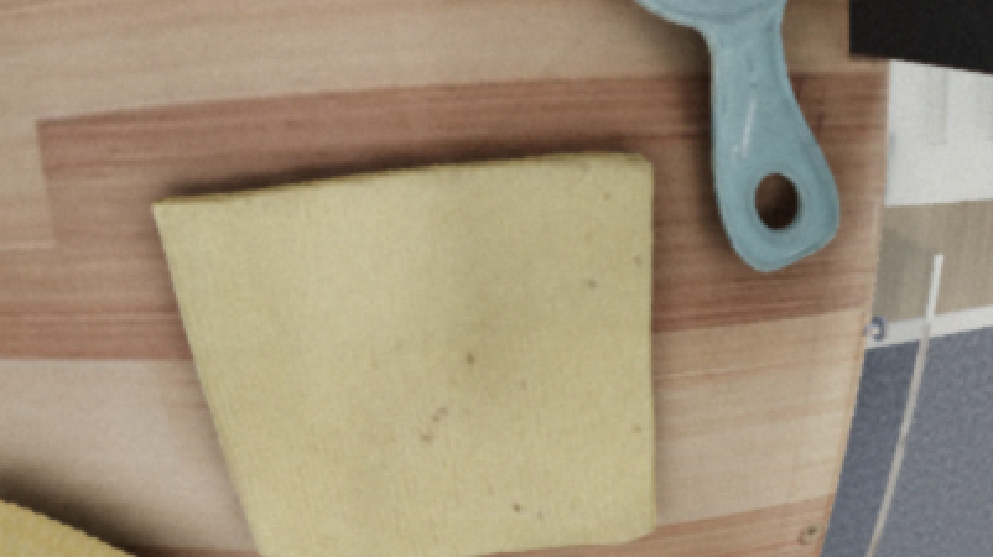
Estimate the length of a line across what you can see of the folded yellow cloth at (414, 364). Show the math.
Real size ≈ 10.4 cm
Opposite edges: (201, 385), (651, 342)
Apparent size = √((651 - 201)² + (385 - 342)²) = 452 px
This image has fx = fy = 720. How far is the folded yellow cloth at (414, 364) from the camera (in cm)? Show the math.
Distance = focal length × real size / apparent size = 720 × 10.4 / 452 = 16.6 cm
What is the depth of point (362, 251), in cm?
14.9
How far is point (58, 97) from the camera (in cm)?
14.3
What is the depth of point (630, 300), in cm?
15.6
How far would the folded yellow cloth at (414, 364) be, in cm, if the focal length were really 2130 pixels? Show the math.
Distance = focal length × real size / apparent size = 2130 × 10.4 / 452 = 49.0 cm
